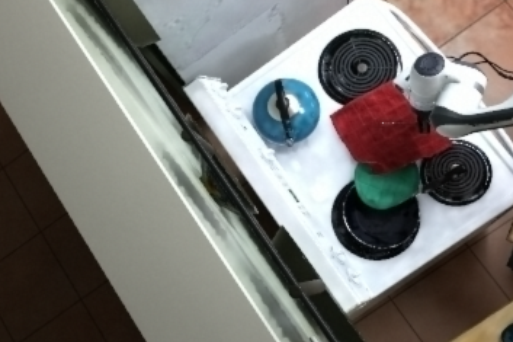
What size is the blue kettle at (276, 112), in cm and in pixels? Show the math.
True size ≈ 19.7 cm
Opposite edges: (251, 112), (319, 112)
Size in the image = 319 − 251 = 68 px
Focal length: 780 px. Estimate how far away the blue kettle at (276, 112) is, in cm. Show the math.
Distance from the camera = focal length × true size / size in the image = 780 × 19.7 / 68 = 226.0 cm
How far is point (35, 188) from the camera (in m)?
3.529
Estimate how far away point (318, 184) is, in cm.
230.8
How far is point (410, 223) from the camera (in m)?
2.198
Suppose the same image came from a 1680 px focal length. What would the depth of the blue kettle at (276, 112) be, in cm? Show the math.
Distance from the camera = focal length × true size / size in the image = 1680 × 19.7 / 68 = 486.7 cm
